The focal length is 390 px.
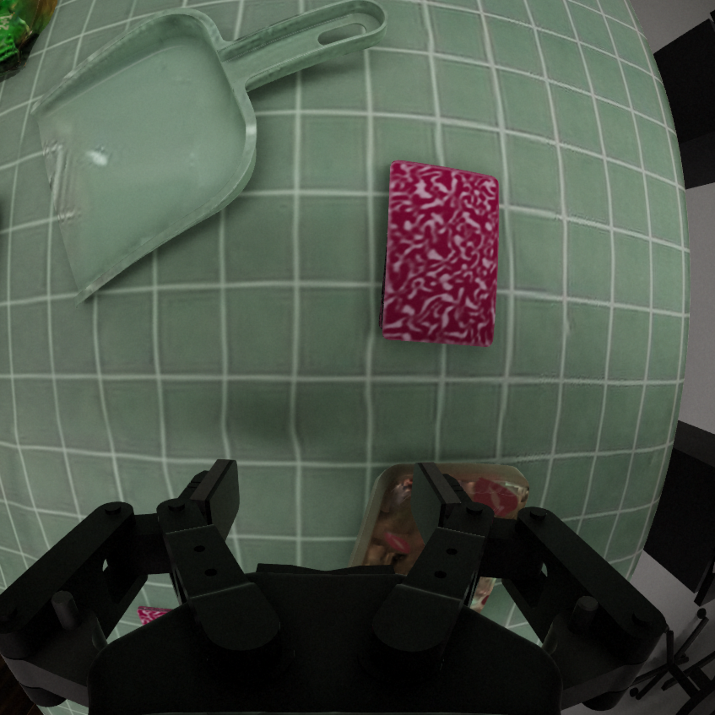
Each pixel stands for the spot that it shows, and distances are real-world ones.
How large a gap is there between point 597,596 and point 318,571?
6.2 centimetres

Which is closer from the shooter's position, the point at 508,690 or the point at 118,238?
the point at 508,690

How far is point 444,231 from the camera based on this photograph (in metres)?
0.182

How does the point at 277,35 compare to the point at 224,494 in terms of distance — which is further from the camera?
the point at 277,35

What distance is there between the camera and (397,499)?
6.86 inches

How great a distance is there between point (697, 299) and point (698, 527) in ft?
3.652

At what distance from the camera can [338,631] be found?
0.058 m

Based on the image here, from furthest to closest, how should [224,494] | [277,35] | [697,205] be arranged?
[697,205] → [277,35] → [224,494]

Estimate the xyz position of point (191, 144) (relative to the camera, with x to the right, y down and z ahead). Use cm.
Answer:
(-8.6, -11.6, 17.7)

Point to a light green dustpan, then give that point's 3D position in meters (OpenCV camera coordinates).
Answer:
(101, 129), at (-0.145, -0.137, 0.169)

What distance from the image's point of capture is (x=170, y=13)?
140 mm

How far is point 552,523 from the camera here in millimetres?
94

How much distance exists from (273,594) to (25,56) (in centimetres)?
35.7

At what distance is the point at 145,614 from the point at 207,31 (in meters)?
0.365

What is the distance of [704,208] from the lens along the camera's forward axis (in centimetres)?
95.3

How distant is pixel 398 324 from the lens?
0.186 metres

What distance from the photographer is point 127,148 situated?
0.173 m

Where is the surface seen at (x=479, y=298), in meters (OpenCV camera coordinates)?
(0.060, -0.029, 0.188)
